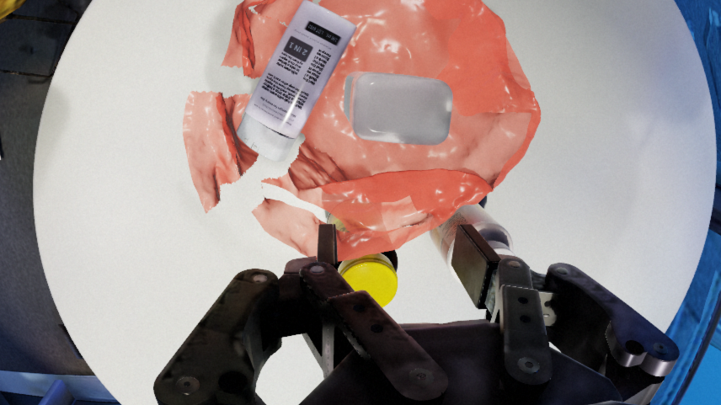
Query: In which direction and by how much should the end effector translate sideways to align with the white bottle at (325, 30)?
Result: Looks like 31 millimetres to the left.
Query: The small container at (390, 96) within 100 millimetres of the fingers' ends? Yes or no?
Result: yes
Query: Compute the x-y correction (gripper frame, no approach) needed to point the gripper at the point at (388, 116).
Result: Shift 4 millimetres to the right and 50 millimetres up.
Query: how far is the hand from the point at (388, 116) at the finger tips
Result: 76 millimetres in a straight line.
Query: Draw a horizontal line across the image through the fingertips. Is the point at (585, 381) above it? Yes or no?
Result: No.
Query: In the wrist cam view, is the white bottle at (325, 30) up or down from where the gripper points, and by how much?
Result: Estimate: 103 millimetres up.
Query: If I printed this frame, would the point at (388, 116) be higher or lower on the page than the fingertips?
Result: In the frame, the point at (388, 116) appears higher than the fingertips.
